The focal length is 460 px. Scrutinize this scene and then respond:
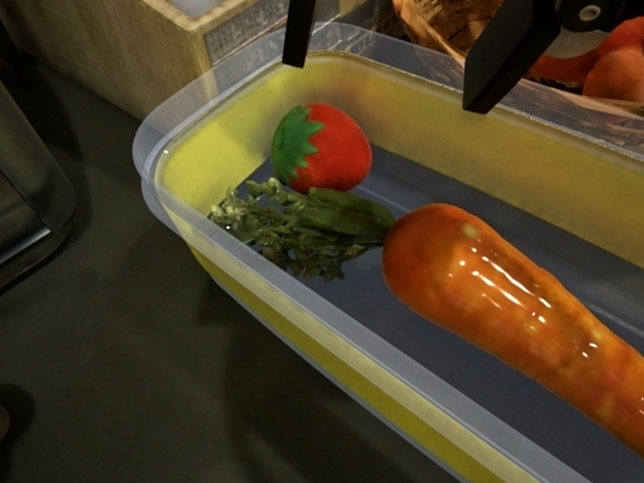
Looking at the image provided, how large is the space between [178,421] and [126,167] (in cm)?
14.7

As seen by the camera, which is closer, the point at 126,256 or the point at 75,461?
the point at 75,461

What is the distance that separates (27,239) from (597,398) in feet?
0.726

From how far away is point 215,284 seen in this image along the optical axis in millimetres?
205

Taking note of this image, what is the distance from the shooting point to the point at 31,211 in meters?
0.191

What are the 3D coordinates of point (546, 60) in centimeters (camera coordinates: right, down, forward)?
(10.0, -8.1, 20.0)

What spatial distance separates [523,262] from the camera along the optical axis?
0.152m

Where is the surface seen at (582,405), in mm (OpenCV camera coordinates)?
(78, 49, 145)

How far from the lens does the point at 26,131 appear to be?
0.591 ft

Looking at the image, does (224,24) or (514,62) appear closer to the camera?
(514,62)

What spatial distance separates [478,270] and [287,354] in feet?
0.265

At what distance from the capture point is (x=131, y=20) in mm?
197

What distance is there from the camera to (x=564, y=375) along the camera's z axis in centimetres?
14.4

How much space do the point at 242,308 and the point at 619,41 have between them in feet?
0.630

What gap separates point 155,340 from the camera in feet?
0.626

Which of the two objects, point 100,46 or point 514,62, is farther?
point 100,46

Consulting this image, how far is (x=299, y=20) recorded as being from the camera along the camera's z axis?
0.111 m
